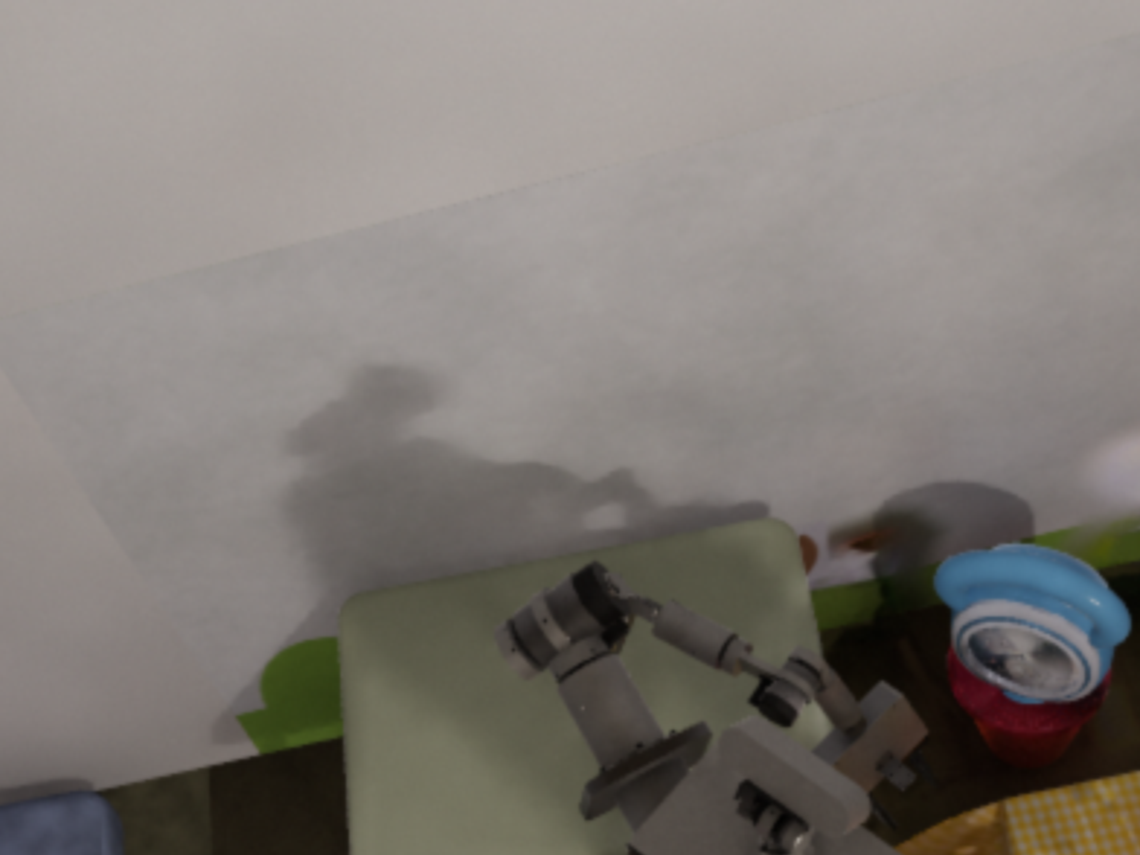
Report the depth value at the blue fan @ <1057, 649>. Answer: About 10.1 ft.
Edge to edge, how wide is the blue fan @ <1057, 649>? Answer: About 1.0 ft.
